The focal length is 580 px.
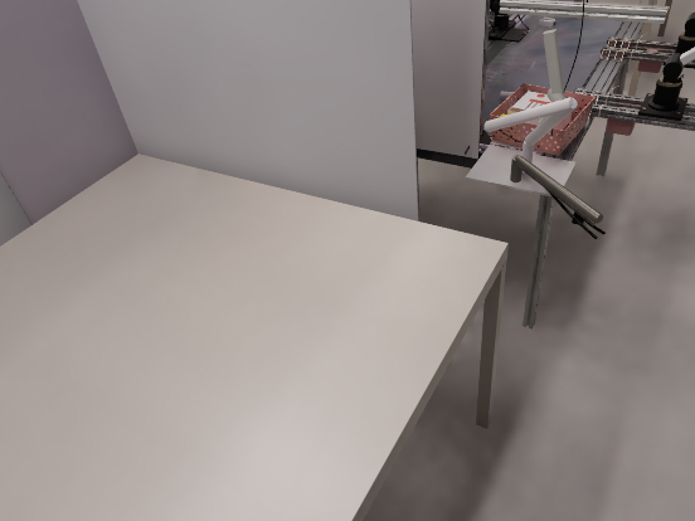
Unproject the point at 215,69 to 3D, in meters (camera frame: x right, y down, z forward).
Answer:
(-0.353, -0.511, 1.590)

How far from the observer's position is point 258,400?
1146 millimetres

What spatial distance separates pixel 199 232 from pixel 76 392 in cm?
55.7

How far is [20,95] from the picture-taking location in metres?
1.627

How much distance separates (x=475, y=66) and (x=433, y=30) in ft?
0.510

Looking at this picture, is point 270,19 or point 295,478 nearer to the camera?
point 295,478

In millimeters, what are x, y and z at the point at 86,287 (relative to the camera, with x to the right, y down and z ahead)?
(-663, 70, 1484)

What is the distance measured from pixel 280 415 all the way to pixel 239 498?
17.6cm

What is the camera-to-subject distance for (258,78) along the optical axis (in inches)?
60.28

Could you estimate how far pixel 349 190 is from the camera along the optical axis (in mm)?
1609

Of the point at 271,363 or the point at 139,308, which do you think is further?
the point at 139,308

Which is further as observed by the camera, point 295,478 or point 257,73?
point 257,73

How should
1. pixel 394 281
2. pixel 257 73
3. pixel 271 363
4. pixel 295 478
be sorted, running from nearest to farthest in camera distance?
pixel 295 478, pixel 271 363, pixel 394 281, pixel 257 73

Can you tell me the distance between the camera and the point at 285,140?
5.308 feet

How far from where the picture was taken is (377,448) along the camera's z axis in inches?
40.62

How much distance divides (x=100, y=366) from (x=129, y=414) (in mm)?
169

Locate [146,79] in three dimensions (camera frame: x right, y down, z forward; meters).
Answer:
(-0.596, -0.534, 1.760)

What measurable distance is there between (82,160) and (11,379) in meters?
0.810

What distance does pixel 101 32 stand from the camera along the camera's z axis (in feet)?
5.688

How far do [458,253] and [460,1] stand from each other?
2.311 ft

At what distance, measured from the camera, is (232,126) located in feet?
5.555

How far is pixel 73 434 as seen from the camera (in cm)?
113.4

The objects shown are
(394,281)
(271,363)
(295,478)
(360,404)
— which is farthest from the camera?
(394,281)
